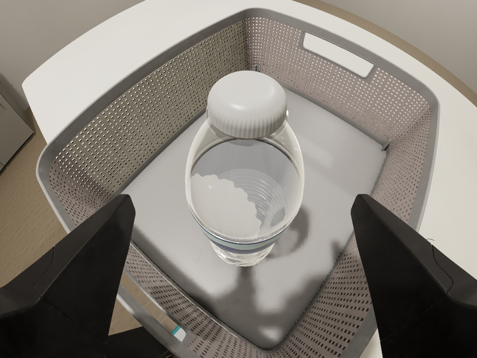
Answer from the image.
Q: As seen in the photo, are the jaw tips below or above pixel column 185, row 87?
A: below
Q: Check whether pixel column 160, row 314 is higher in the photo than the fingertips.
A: no
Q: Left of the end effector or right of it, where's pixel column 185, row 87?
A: left
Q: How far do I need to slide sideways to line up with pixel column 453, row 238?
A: right 12.8 inches
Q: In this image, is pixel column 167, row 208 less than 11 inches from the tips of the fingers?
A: yes
